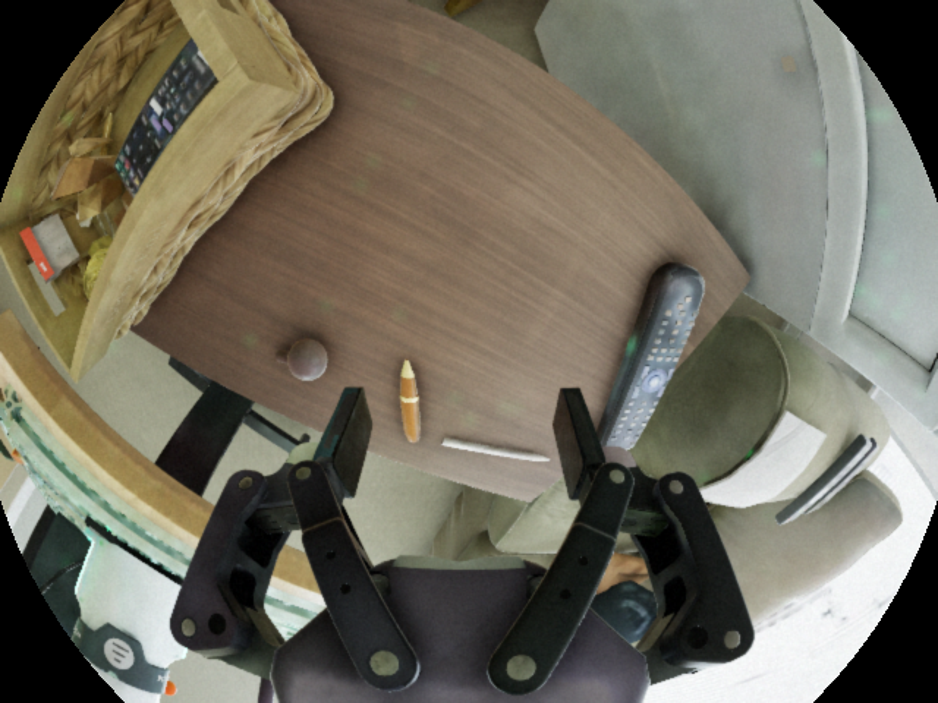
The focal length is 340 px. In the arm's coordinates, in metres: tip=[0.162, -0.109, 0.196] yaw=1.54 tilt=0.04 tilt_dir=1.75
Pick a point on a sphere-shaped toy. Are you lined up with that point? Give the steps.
Sphere-shaped toy: at (309, 366)
Going straight down, the gripper lands at: (458, 272)
Error right in the picture ≈ -0.123 m
Error up in the picture ≈ -0.062 m
Picture right, in the arm's axes = (cos(yaw), sin(yaw)) = (cos(1.54), sin(1.54)) = (0.031, 1.000)
Picture up, in the arm's axes = (-sin(yaw), cos(yaw)) = (-1.000, 0.031)
Move = error right * picture right + error up * picture up = -0.123 * (0.031, 1.000) + (-0.062) * (-1.000, 0.031) = (0.058, -0.125) m
New position = tip + move = (0.162, -0.109) + (0.058, -0.125) = (0.220, -0.234) m
Length of the move = sqrt(0.058^2 + (-0.125)^2) = 0.138 m
Lined up (within 0.02 m)? 0.138 >= 0.02, so no
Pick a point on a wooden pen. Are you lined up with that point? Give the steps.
Wooden pen: at (411, 416)
Going straight down, the gripper lands at: (458, 272)
Error right in the picture ≈ -0.048 m
Error up in the picture ≈ -0.136 m
Picture right, in the arm's axes = (cos(yaw), sin(yaw)) = (cos(1.54), sin(1.54)) = (0.031, 1.000)
Picture up, in the arm's axes = (-sin(yaw), cos(yaw)) = (-1.000, 0.031)
Move = error right * picture right + error up * picture up = -0.048 * (0.031, 1.000) + (-0.136) * (-1.000, 0.031) = (0.135, -0.052) m
New position = tip + move = (0.162, -0.109) + (0.135, -0.052) = (0.297, -0.161) m
Length of the move = sqrt(0.135^2 + (-0.052)^2) = 0.145 m
Lined up (within 0.02 m)? 0.145 >= 0.02, so no
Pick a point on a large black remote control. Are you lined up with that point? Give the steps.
Large black remote control: at (663, 334)
Going straight down, the gripper lands at: (458, 272)
Error right in the picture ≈ 0.173 m
Error up in the picture ≈ -0.042 m
Picture right, in the arm's axes = (cos(yaw), sin(yaw)) = (cos(1.54), sin(1.54)) = (0.031, 1.000)
Picture up, in the arm's axes = (-sin(yaw), cos(yaw)) = (-1.000, 0.031)
Move = error right * picture right + error up * picture up = 0.173 * (0.031, 1.000) + (-0.042) * (-1.000, 0.031) = (0.047, 0.172) m
New position = tip + move = (0.162, -0.109) + (0.047, 0.172) = (0.209, 0.063) m
Length of the move = sqrt(0.047^2 + 0.172^2) = 0.178 m
Lined up (within 0.02 m)? 0.178 >= 0.02, so no
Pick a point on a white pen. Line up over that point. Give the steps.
White pen: at (537, 459)
Going straight down, the gripper lands at: (458, 272)
Error right in the picture ≈ 0.084 m
Error up in the picture ≈ -0.215 m
Picture right, in the arm's axes = (cos(yaw), sin(yaw)) = (cos(1.54), sin(1.54)) = (0.031, 1.000)
Picture up, in the arm's axes = (-sin(yaw), cos(yaw)) = (-1.000, 0.031)
Move = error right * picture right + error up * picture up = 0.084 * (0.031, 1.000) + (-0.215) * (-1.000, 0.031) = (0.218, 0.077) m
New position = tip + move = (0.162, -0.109) + (0.218, 0.077) = (0.380, -0.032) m
Length of the move = sqrt(0.218^2 + 0.077^2) = 0.231 m
Lined up already (within 0.02 m)? 0.231 >= 0.02, so no
